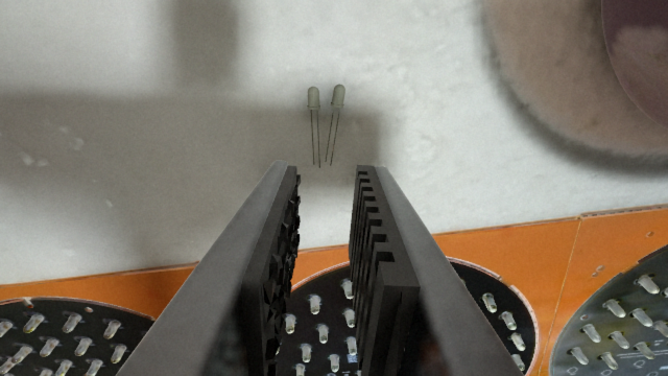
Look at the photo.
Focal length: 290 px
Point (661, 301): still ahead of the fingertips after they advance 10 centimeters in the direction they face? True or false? False.
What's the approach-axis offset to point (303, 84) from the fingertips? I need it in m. 0.061 meters.
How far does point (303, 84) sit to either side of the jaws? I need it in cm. 1.1 centimeters left.
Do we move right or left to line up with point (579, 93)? Right.
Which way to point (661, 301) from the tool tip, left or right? Right.
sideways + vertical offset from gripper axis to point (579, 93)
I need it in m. 0.105 meters right, 0.020 meters up.
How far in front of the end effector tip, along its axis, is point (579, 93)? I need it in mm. 62 millimeters.
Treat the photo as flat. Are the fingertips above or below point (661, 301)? Above.
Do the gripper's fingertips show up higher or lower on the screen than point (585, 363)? Higher.
